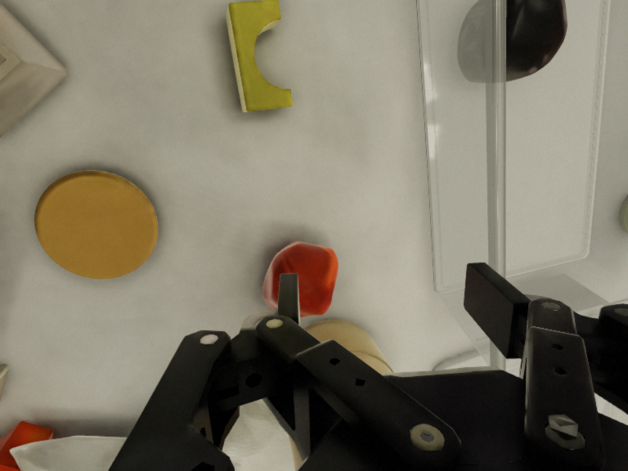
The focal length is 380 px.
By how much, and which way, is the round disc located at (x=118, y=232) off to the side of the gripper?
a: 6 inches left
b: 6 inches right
a
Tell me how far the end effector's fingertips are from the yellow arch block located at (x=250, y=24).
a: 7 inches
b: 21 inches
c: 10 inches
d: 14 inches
a
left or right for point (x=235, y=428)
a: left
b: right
a
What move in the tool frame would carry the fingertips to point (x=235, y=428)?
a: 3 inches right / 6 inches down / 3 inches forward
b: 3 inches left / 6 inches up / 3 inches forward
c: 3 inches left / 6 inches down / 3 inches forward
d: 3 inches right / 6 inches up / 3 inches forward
c
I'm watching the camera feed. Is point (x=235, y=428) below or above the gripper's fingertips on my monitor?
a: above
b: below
b
